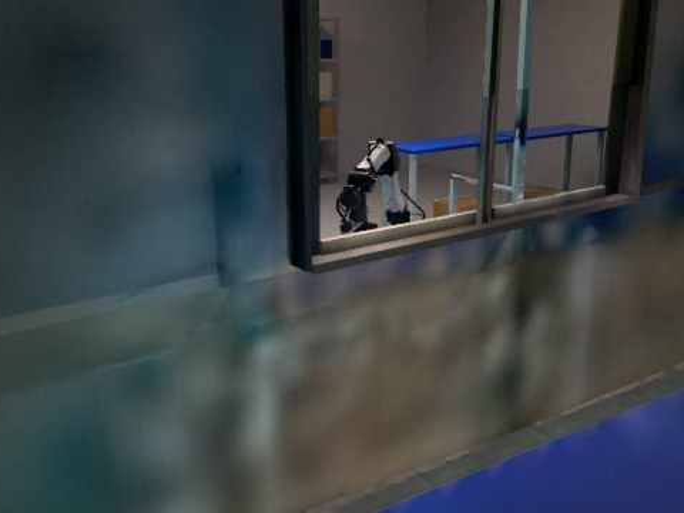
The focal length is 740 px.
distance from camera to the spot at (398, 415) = 264 cm
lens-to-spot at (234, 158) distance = 201 cm
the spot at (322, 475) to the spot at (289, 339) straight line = 53 cm
